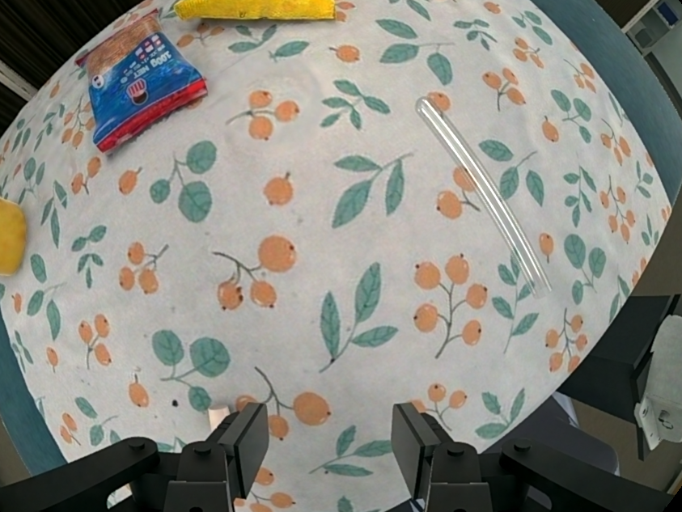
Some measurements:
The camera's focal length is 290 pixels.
What's the distance between the yellow tape roll at (8, 239) and the clear tube at (434, 116), in cm?
=> 47.1 centimeters
What's the distance to the clear tube at (434, 116) from the camera position, in cm?
=> 21.1 centimeters
From the viewpoint of this shot, is the spot at (559, 60) under 50 centimeters away? Reply YES or NO.
=> YES
From this vantage point, how far off is the spot at (135, 406), in cm?
=> 19.8 centimeters
Let me know the depth of the spot at (318, 339). I need it in cm.
=> 21.0 centimeters
